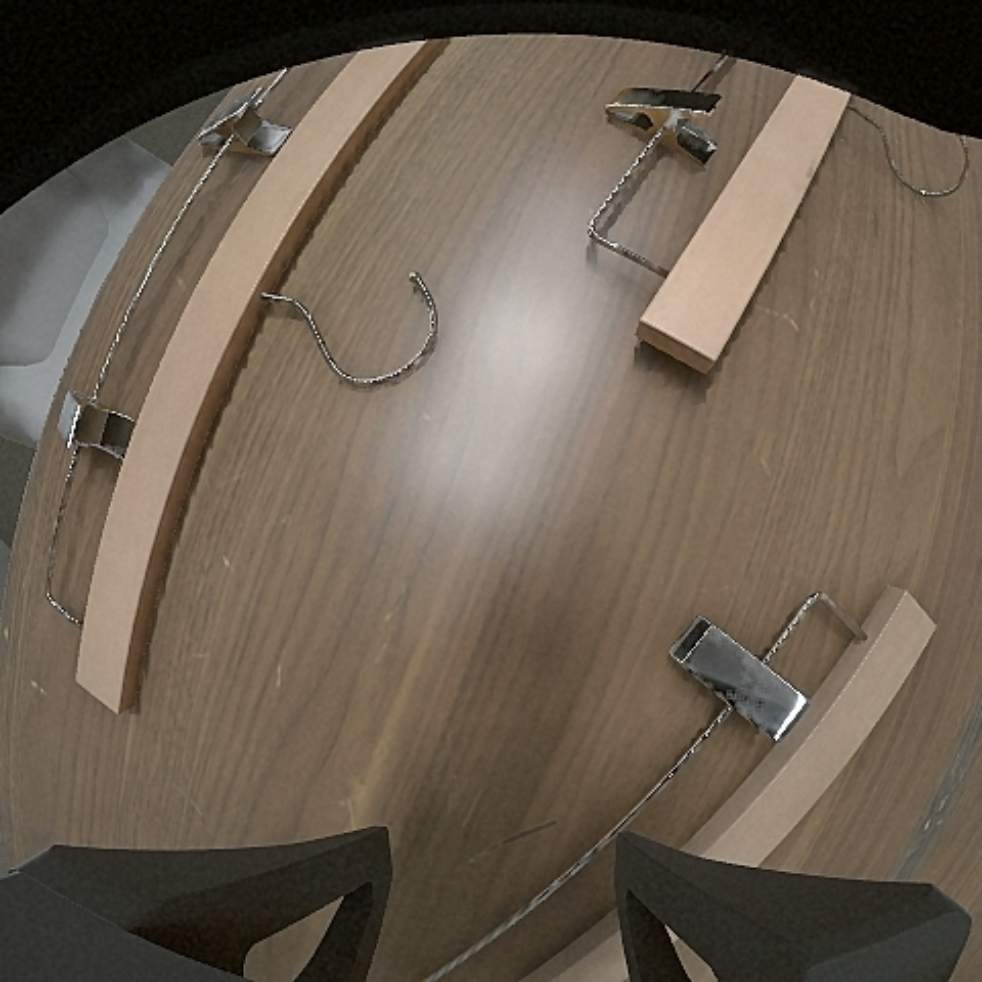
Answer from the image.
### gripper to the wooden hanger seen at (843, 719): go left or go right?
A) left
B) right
B)

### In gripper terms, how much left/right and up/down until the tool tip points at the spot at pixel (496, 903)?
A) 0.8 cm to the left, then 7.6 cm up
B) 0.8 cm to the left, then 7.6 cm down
B)

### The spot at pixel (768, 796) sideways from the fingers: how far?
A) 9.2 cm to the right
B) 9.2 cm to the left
A)

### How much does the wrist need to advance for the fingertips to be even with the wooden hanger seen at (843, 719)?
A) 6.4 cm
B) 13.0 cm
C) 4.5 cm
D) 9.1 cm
A)

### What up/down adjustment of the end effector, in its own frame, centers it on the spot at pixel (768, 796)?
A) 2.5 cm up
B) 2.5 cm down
B)

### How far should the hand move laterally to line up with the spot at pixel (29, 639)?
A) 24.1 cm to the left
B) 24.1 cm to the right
A)

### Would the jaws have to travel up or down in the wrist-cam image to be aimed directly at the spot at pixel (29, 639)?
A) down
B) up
B)

